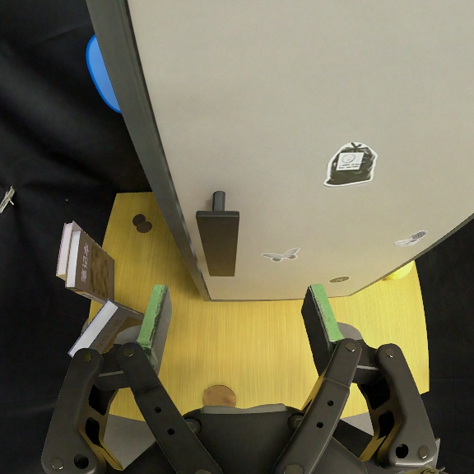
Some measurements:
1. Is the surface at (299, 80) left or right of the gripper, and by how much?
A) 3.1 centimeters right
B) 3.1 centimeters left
A) 3.1 centimeters right
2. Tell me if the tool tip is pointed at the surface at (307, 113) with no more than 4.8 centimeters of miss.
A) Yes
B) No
B) No
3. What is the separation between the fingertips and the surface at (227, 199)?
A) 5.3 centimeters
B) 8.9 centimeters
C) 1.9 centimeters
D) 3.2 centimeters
B) 8.9 centimeters
